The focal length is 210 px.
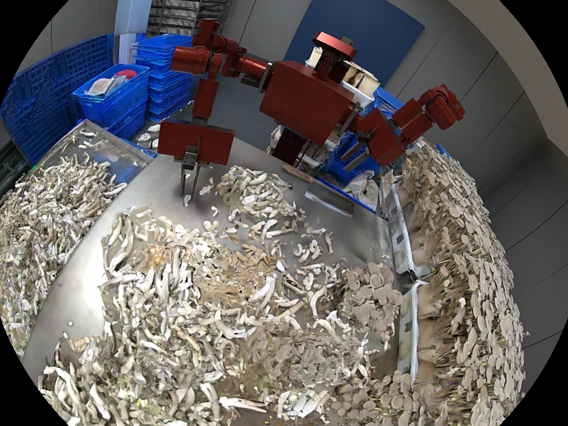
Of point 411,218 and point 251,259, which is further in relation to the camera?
point 411,218

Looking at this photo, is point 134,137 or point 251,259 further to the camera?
point 134,137

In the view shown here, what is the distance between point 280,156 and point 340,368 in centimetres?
113.0

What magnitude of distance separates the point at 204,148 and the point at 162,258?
25.4 cm

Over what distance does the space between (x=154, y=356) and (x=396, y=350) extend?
0.621 m

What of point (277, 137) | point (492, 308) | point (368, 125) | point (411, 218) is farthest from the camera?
point (277, 137)

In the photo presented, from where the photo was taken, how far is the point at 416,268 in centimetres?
55.6

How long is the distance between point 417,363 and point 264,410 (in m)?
0.394

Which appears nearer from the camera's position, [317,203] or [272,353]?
[272,353]

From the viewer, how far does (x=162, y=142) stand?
14.72 inches

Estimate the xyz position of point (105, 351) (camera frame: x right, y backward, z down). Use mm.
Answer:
(-250, -167, 194)

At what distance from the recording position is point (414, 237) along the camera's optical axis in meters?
0.609

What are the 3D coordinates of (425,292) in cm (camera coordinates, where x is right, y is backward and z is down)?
(40.6, -47.2, 22.6)

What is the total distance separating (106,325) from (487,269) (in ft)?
2.812

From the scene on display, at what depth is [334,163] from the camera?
191.9 cm

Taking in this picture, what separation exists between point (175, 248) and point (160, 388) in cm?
29.3

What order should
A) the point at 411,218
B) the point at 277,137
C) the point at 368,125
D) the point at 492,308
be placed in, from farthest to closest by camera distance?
the point at 277,137, the point at 411,218, the point at 368,125, the point at 492,308

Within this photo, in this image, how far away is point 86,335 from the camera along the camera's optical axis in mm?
228

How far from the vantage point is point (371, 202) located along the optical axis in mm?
1669

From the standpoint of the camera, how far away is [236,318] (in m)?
0.388

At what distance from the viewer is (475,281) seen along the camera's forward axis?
0.313m

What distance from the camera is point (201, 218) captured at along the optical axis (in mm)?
491

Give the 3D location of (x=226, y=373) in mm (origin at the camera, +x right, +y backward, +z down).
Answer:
(-111, -311, 311)
